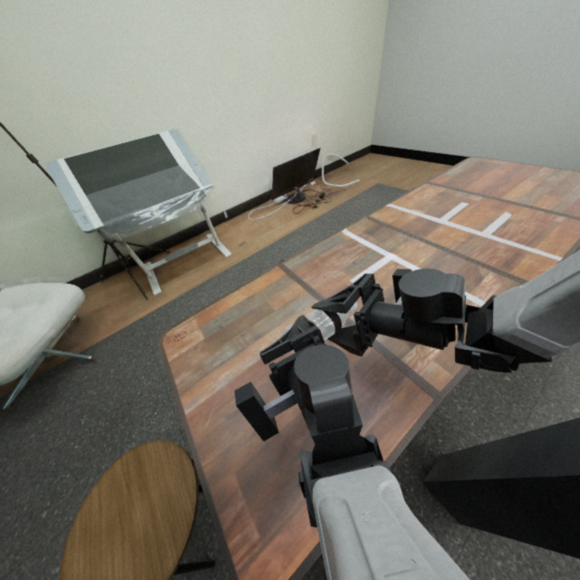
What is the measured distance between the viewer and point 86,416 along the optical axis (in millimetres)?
1200

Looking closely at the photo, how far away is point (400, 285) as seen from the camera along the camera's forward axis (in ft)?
0.951

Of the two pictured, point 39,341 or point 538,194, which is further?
point 39,341

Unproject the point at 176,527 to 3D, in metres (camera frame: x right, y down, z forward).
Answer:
(-0.289, 0.604, 0.537)

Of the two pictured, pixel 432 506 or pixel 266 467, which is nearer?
pixel 266 467

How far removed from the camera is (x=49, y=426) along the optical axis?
1.190 m

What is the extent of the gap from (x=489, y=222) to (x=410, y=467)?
1022mm

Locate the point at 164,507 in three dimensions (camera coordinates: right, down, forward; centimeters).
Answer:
(-33.6, 58.3, 56.5)

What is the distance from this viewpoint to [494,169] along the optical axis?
107.1 cm

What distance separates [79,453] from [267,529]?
1.349 m

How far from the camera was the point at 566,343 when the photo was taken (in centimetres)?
20.8

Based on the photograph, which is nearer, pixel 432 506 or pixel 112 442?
pixel 432 506

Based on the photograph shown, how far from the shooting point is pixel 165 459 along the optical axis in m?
0.638

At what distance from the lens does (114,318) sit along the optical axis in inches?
67.06

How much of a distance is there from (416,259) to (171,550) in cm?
103.9

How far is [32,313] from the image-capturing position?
1201 millimetres

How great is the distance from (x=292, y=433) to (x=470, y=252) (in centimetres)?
77.2
